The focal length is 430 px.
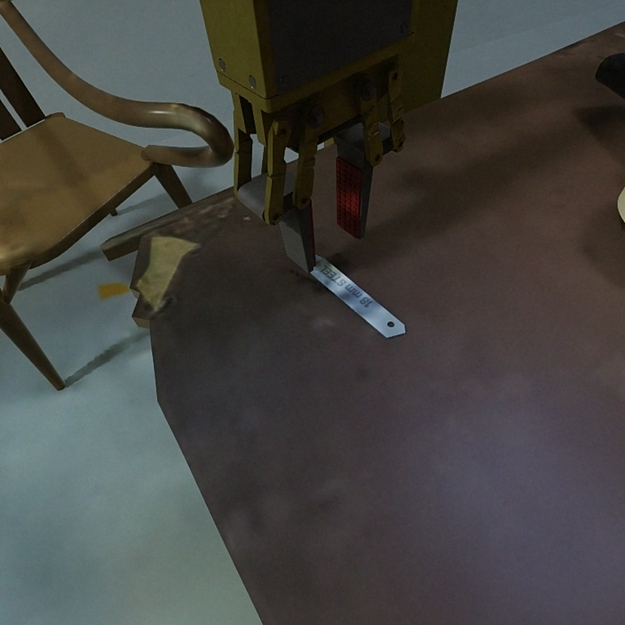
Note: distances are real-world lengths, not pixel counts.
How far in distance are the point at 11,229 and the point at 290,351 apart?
0.880 metres

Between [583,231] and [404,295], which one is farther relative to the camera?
[583,231]

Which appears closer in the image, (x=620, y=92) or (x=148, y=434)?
(x=620, y=92)

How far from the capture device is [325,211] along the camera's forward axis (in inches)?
14.26

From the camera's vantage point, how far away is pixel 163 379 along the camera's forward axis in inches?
10.76

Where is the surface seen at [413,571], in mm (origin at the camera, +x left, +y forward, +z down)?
(-48, 202, 122)

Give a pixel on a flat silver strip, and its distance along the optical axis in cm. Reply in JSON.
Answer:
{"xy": [332, 274], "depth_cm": 31.5}

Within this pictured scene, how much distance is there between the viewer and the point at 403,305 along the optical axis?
0.297 metres

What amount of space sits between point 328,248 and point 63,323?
1.182 metres

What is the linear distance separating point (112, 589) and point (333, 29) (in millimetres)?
1018

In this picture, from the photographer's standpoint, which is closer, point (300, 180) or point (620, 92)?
point (300, 180)

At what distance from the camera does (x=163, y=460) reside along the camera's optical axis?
0.990 metres

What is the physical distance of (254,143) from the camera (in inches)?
69.58

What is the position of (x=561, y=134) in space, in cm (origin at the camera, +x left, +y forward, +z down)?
(-23.6, 40.8, -16.9)

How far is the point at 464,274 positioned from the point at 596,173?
17.4cm

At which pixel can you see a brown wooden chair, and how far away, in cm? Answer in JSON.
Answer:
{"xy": [73, 163], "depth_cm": 100.6}

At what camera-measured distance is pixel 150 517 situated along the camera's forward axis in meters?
0.917

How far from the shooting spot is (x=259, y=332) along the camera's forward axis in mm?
291

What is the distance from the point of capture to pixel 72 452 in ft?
3.330
